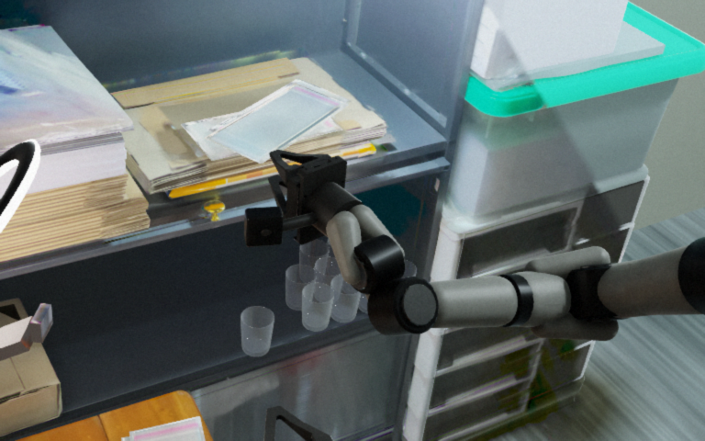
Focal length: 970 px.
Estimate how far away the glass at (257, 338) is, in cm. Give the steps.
Actual size ≈ 7.6 cm
Opposite edges: (257, 306), (257, 356)
Size in the image = 356 - 306 = 50 px
Distance from the camera = focal length * actual size / size in the image = 970 * 7.6 / 50 = 147.4 cm
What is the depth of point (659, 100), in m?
1.605
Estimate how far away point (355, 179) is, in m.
1.394
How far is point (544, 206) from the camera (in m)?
1.598
